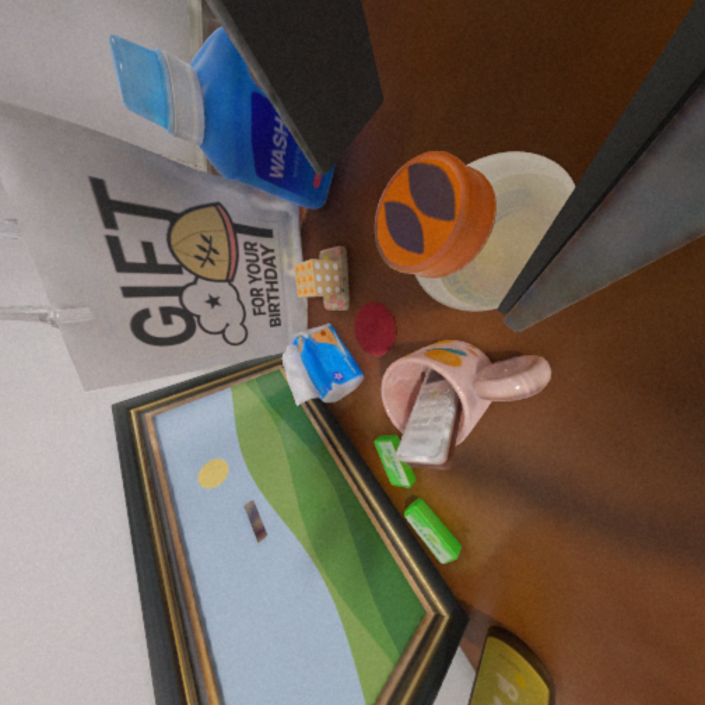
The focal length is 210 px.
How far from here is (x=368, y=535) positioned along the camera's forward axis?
1.253 feet

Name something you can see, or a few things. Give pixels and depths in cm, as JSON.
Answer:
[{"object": "pink mug", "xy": [512, 376], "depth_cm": 16.3}, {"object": "tissue pack", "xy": [315, 371], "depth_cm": 36.4}]

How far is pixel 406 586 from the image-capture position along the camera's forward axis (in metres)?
0.352

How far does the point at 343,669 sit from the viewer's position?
28.4 centimetres

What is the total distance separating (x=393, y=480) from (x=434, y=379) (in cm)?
22.6

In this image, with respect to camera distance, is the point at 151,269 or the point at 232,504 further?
the point at 232,504

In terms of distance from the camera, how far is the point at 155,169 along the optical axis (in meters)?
0.286

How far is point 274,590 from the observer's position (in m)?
0.311

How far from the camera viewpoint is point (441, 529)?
33.1 cm

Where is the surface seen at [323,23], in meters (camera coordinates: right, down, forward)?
(-0.007, -0.077, 0.049)

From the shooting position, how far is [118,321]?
0.294 metres

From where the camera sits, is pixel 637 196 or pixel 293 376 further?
pixel 293 376

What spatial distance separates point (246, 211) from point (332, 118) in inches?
15.70

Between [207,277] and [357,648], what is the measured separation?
0.599 metres

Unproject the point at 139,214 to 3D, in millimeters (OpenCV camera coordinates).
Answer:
(-285, -185, 280)

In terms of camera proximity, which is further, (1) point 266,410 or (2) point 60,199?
(1) point 266,410

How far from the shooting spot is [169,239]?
0.309m

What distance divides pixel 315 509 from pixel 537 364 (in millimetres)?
411
